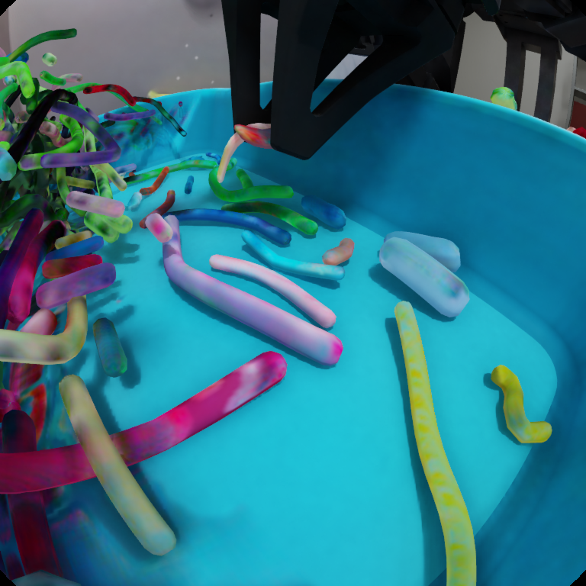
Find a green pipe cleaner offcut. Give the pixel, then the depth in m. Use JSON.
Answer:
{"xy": [308, 228], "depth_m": 0.103}

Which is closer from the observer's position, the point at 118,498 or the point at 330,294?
the point at 118,498

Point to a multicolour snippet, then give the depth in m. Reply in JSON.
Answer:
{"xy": [259, 131], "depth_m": 0.086}

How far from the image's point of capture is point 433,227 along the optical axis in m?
0.09

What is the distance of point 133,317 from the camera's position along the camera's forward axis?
0.252 feet

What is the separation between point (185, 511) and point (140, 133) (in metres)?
0.29

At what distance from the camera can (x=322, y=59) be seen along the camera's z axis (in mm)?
89

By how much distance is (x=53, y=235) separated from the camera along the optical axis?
67 mm

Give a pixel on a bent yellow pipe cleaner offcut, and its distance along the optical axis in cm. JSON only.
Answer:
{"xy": [537, 435], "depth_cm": 3.8}

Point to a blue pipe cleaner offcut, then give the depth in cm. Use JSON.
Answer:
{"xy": [273, 230], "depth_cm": 10.2}

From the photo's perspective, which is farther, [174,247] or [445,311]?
[174,247]

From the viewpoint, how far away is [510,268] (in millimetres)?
71

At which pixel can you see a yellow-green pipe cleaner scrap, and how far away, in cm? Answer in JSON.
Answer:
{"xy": [463, 556], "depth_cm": 2.2}

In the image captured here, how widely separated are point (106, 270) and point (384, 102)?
4.58 inches

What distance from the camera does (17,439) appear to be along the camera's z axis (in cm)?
2.7

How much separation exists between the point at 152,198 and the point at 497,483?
0.671ft

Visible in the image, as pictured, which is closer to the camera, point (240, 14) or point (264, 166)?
point (240, 14)

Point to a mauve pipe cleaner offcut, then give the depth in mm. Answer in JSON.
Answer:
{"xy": [264, 317], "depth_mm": 64}

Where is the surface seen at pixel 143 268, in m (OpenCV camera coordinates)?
(-0.058, -0.009, 0.096)

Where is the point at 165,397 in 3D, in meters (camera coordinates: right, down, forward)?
(-0.030, 0.024, 0.057)

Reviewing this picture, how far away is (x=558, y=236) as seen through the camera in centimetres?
5.4

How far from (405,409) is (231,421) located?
3.7cm

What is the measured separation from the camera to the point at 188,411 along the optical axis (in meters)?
0.05
